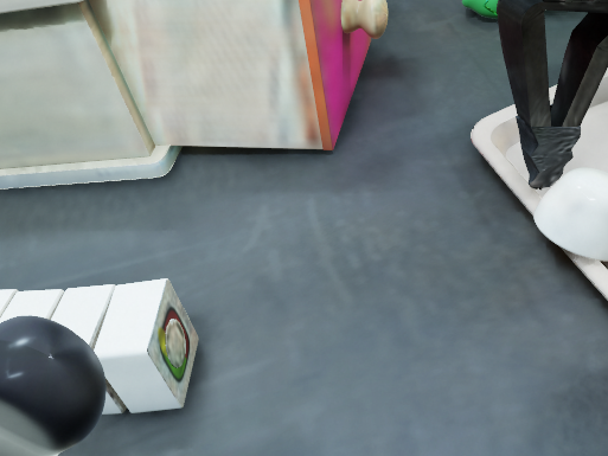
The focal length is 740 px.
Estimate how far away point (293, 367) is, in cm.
28.9
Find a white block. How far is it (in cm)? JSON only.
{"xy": [160, 342], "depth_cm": 27.1}
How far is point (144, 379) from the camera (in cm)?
27.0
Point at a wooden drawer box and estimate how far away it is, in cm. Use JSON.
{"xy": [177, 45], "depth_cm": 36.2}
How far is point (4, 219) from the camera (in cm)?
40.7
